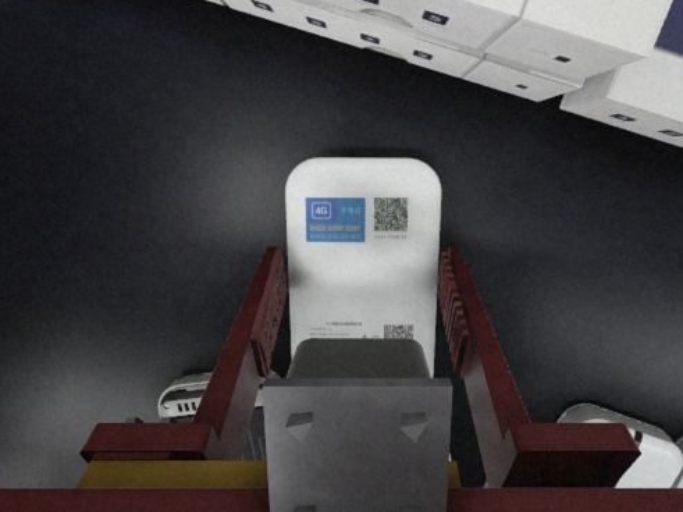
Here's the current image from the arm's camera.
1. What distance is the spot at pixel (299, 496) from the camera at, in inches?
Approximately 2.4in.
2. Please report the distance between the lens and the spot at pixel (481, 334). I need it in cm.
Looks like 11.7cm.
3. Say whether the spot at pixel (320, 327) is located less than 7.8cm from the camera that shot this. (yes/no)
No.
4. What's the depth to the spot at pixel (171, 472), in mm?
The depth is 86mm.
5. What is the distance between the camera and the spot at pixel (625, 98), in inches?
Close to 5.1in.
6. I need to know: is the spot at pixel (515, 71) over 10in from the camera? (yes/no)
No.
